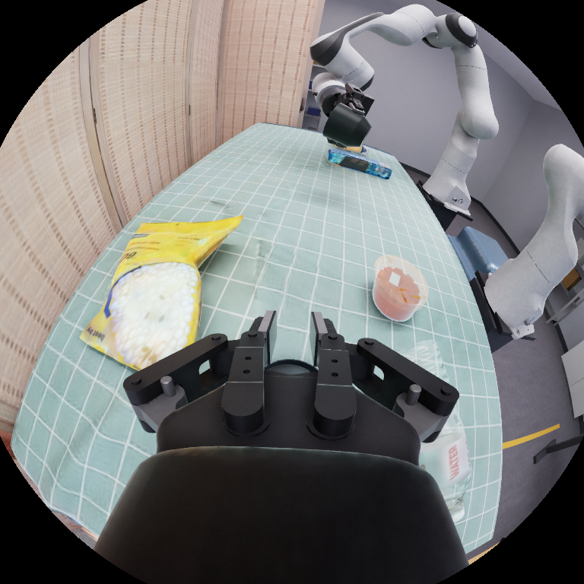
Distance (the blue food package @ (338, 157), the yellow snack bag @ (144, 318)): 657 mm
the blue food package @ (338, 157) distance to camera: 588 mm
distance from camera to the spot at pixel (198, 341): 103 mm
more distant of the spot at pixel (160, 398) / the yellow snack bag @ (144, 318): The yellow snack bag @ (144, 318)
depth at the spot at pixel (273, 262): 321 mm
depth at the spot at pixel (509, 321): 312 mm
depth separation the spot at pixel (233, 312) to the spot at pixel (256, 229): 99 mm
